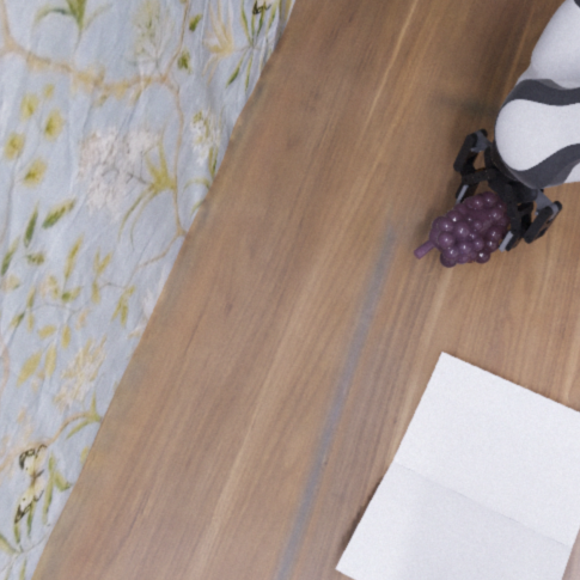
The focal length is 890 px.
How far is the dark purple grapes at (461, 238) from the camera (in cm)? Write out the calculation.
Actual size ~ 10.8 cm
Opposite edges: (444, 266), (492, 191)
Size in the image = sqrt((492 - 444)**2 + (266 - 191)**2) = 89 px
Distance from the camera = focal length * actual size / size in the image = 890 * 10.8 / 89 = 108.0 cm
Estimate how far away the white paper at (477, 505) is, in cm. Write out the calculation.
Actual size ~ 21.7 cm
Opposite edges: (389, 466), (572, 547)
Size in the image = sqrt((572 - 389)**2 + (547 - 466)**2) = 200 px
Distance from the camera = focal length * actual size / size in the image = 890 * 21.7 / 200 = 96.6 cm
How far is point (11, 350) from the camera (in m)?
0.88
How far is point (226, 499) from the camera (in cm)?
103.2
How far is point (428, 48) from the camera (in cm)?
129.7
